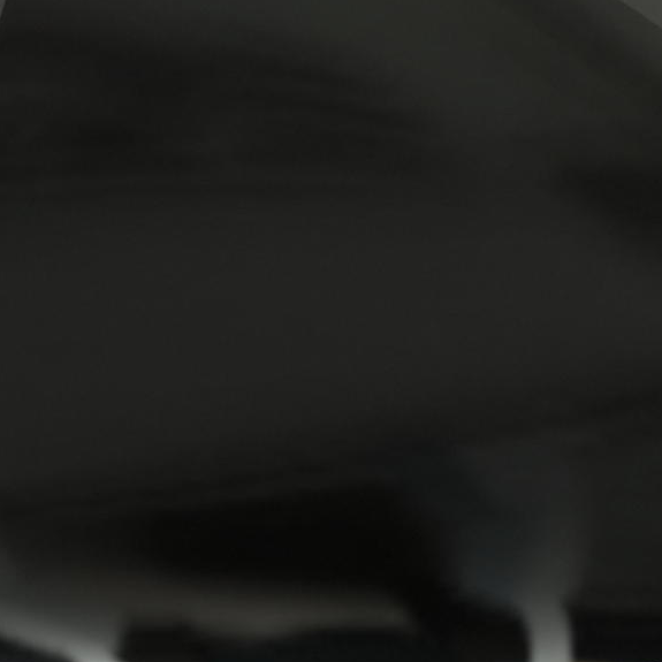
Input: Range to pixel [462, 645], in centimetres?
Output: It's about 6.0cm away.
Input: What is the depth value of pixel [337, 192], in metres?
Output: I'd say 0.033m.
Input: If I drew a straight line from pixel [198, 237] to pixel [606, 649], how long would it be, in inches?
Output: It comes to 2.4in.
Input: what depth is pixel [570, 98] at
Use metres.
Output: Around 0.035m.
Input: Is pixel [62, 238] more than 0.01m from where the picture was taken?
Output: yes
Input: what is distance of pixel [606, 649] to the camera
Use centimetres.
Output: The depth is 6.8cm.
